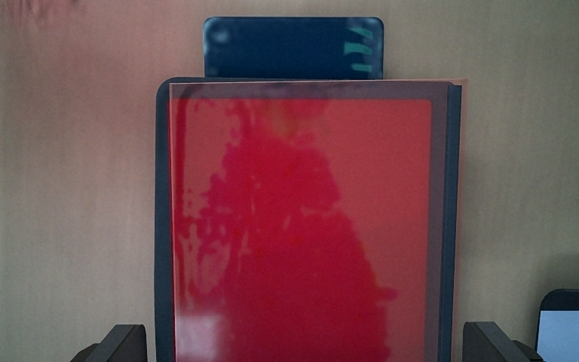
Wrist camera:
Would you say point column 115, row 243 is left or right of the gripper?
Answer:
Left.
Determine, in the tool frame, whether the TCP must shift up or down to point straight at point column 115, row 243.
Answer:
Up.
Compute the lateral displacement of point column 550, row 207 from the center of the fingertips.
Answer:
89 millimetres right.
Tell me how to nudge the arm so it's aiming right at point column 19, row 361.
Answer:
106 millimetres left; 28 millimetres down.
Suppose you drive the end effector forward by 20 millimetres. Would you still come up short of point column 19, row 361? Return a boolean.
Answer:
True
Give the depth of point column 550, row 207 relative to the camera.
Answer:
About 191 millimetres.
